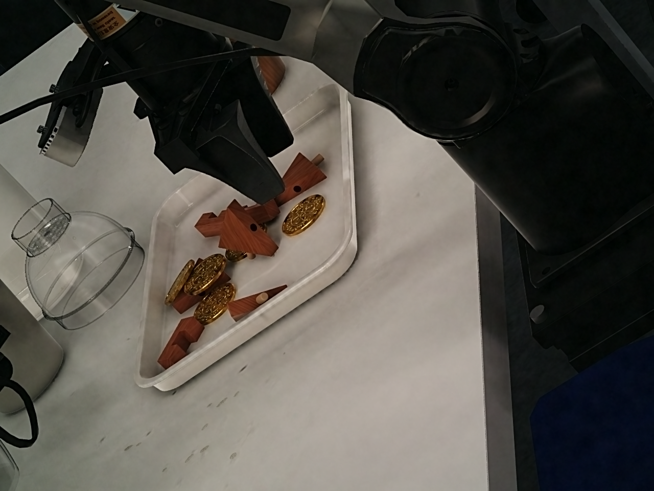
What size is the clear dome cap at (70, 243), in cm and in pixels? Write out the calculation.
Actual span ≈ 9.3 cm
Opposite edges: (44, 199), (109, 309)
Apparent span = √((109 − 44)² + (309 − 199)²) = 128 px
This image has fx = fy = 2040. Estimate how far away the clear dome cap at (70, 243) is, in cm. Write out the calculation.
Depth = focal length × actual span ÷ apparent span = 2040 × 9.3 ÷ 128 = 148.2 cm
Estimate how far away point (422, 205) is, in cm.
123.2
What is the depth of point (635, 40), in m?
2.832
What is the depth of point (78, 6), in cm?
120.8
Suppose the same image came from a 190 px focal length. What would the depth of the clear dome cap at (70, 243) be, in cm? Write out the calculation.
Depth = focal length × actual span ÷ apparent span = 190 × 9.3 ÷ 128 = 13.8 cm
